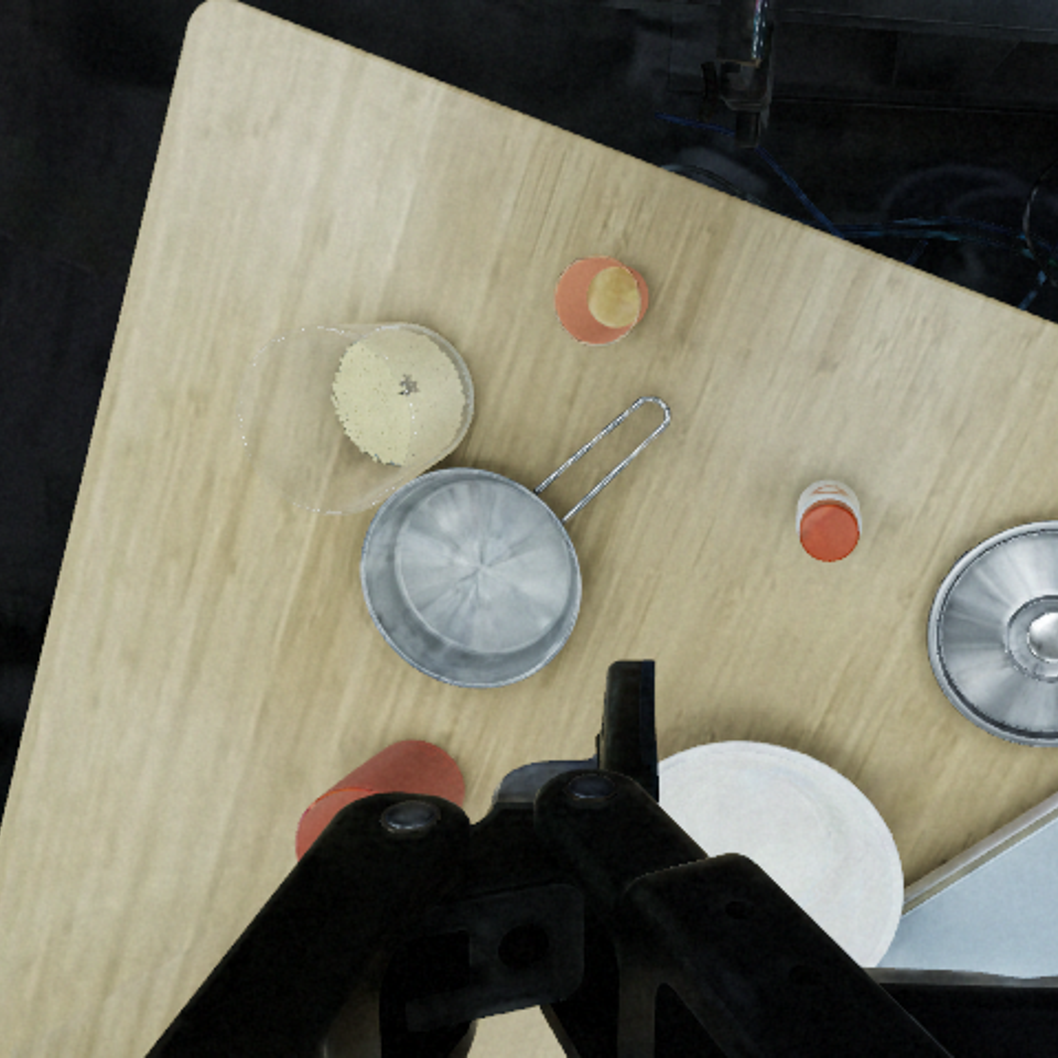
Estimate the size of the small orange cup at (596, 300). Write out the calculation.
True span ≈ 4.3 cm
Opposite edges: (565, 332), (630, 267)
Apparent span = √((630 − 565)² + (332 − 267)²) = 92 px
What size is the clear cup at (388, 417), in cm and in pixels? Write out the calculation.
True span ≈ 11.6 cm
Opposite edges: (238, 422), (471, 415)
Apparent span = √((471 − 238)² + (422 − 415)²) = 233 px
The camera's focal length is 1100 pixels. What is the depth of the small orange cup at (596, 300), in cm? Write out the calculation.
Depth = focal length × true span ÷ apparent span = 1100 × 4.3 ÷ 92 = 51.4 cm
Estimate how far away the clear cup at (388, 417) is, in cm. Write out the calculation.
Depth = focal length × true span ÷ apparent span = 1100 × 11.6 ÷ 233 = 54.8 cm
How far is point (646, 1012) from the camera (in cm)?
9.3
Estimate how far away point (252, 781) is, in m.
0.664
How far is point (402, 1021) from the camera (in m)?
0.111
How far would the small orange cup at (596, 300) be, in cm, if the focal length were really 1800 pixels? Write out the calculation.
Depth = focal length × true span ÷ apparent span = 1800 × 4.3 ÷ 92 = 84.1 cm
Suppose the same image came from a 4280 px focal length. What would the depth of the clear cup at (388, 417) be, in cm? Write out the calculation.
Depth = focal length × true span ÷ apparent span = 4280 × 11.6 ÷ 233 = 213.1 cm
